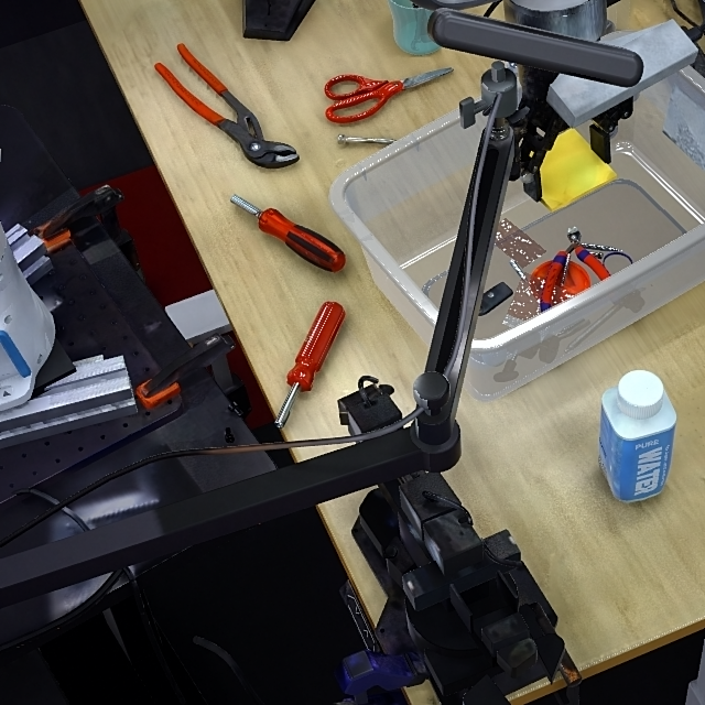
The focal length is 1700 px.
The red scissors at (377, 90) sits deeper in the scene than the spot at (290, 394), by 26 centimeters.
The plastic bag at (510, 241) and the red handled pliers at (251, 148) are 32 centimeters apart.
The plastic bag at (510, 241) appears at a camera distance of 180 centimeters.
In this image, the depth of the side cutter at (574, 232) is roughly 180 centimeters.
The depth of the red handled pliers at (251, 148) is 191 centimeters.
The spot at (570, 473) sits 163 centimeters from the camera.
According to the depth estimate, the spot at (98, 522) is 166 centimeters from the camera.
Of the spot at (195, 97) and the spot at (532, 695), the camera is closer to the spot at (532, 695).
